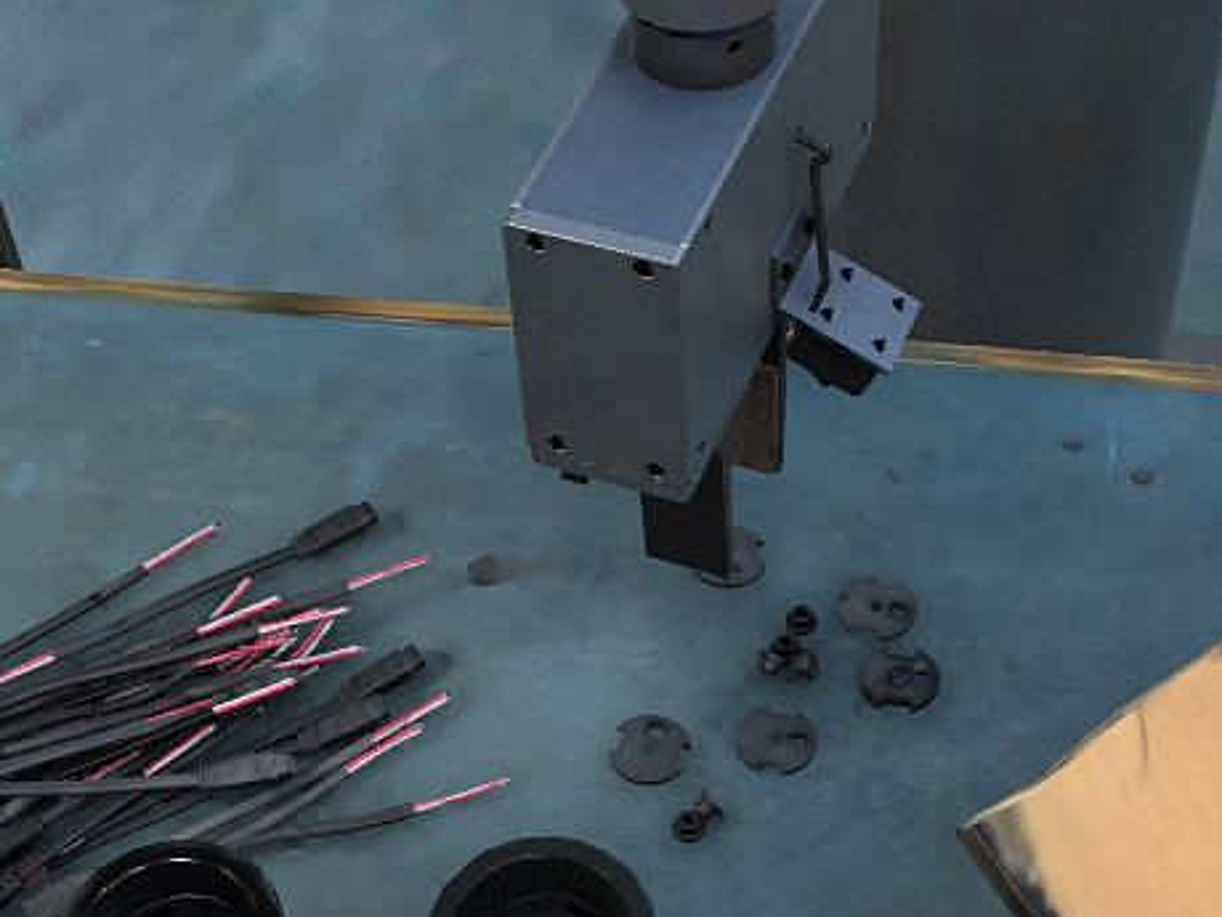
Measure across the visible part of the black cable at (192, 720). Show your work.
True size ≈ 8.1 cm
Edges: (40, 781), (297, 680)
Size in pixels = sqrt((297 - 40)^2 + (781 - 680)^2) = 276 px
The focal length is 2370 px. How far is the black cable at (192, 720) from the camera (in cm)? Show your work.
Depth = focal length * true size / size in pixels = 2370 * 8.1 / 276 = 69.6 cm
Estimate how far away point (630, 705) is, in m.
0.71
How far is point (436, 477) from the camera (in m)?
0.77
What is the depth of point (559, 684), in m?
0.72
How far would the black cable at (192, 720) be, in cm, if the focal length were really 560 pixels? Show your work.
Depth = focal length * true size / size in pixels = 560 * 8.1 / 276 = 16.4 cm
